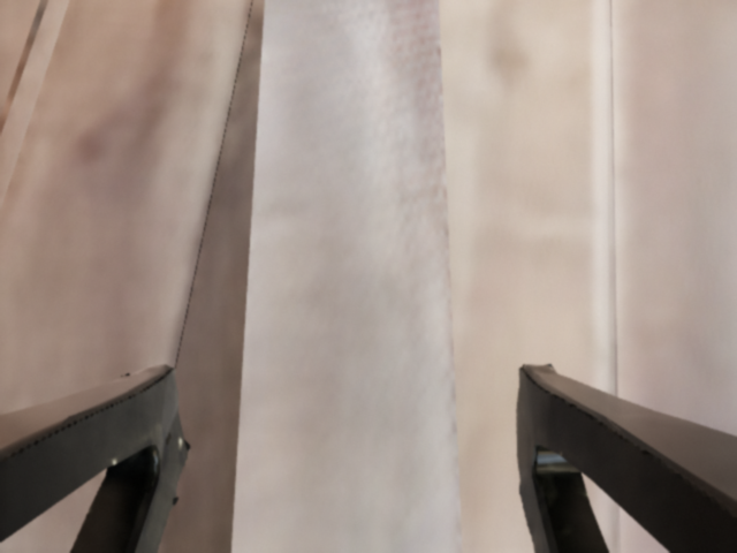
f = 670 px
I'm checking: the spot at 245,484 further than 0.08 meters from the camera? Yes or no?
Yes
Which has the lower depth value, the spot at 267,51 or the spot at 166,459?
The spot at 166,459
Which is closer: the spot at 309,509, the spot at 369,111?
The spot at 309,509
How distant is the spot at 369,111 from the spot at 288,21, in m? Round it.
0.03 meters
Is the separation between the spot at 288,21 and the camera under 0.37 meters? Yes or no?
Yes
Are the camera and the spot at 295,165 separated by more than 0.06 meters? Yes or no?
Yes
